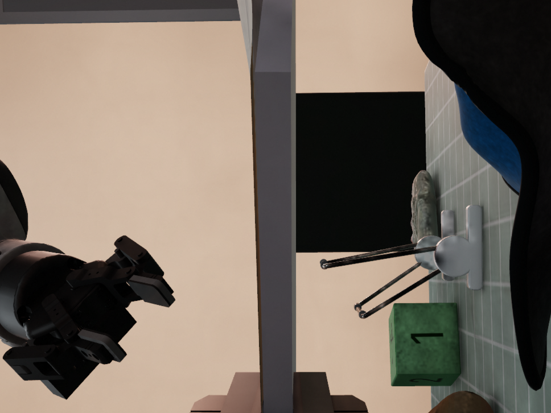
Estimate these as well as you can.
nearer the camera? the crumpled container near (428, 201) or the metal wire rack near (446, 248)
metal wire rack
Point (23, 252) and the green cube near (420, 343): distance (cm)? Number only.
38.6
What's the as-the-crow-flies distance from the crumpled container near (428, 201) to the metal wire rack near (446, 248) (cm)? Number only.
25.0
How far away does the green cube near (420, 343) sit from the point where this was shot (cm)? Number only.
83.4
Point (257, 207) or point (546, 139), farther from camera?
point (546, 139)
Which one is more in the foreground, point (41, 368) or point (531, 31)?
point (531, 31)
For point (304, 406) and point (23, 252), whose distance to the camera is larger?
point (23, 252)
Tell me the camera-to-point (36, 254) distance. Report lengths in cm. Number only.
70.6
